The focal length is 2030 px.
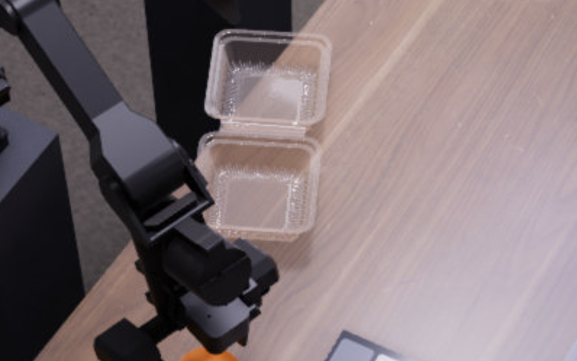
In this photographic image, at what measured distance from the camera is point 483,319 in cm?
209.5

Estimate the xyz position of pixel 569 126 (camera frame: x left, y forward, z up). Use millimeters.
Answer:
(-311, 2247, 59)

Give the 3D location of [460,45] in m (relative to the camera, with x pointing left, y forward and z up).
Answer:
(-0.197, 2.321, 0.154)

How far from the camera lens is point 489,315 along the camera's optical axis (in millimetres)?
2099

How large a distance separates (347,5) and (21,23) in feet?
2.05

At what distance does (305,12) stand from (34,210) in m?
1.32

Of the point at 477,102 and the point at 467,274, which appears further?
the point at 477,102

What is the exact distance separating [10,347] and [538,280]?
2.133 ft

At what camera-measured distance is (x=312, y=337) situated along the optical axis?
2.08 m

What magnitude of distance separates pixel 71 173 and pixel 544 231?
131.3 cm

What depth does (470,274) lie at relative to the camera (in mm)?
2129

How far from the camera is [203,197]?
1841 millimetres

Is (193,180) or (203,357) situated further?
(203,357)

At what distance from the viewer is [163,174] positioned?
181.4 cm

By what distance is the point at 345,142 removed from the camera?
223.8cm

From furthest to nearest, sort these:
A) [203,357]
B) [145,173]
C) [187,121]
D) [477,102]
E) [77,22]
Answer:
1. [77,22]
2. [187,121]
3. [477,102]
4. [203,357]
5. [145,173]

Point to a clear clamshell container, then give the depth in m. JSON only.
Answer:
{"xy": [271, 80], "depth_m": 2.290}

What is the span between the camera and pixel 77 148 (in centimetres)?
334.5
